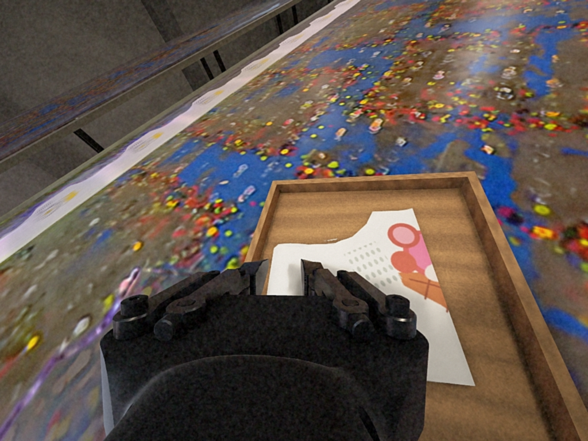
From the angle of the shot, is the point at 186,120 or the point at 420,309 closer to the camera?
the point at 420,309

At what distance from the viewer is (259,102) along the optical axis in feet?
1.682

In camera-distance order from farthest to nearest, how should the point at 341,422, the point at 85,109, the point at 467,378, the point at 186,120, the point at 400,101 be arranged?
the point at 85,109 → the point at 186,120 → the point at 400,101 → the point at 467,378 → the point at 341,422

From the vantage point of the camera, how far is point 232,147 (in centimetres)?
40.6

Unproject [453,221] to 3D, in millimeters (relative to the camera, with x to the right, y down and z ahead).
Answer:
(161, 1, 196)

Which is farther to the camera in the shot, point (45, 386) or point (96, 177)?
point (96, 177)

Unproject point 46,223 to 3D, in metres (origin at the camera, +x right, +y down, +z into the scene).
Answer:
(-0.513, 0.007, 0.406)

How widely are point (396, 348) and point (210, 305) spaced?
0.198 feet

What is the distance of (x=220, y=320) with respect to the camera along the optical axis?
6.3cm

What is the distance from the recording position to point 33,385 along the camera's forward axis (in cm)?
21.0

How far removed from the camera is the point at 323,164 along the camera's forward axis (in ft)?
1.008

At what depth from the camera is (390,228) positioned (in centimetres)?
20.3

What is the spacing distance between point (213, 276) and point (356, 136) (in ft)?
1.048

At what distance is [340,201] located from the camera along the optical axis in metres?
0.245

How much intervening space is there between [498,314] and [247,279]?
7.36 inches

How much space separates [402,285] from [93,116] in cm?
142.8

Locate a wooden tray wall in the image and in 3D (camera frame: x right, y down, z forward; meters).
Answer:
[289, 185], at (-0.006, -0.047, 0.265)

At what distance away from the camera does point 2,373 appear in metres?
0.227
